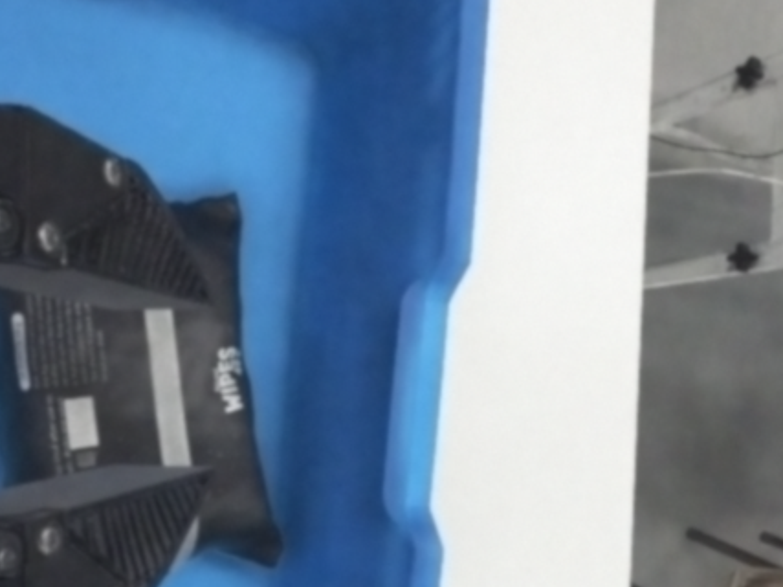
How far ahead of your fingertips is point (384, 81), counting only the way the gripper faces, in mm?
83 mm
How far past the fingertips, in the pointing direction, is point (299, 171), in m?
0.105 m
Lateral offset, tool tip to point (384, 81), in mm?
right: 38 mm
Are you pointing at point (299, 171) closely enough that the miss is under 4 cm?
no
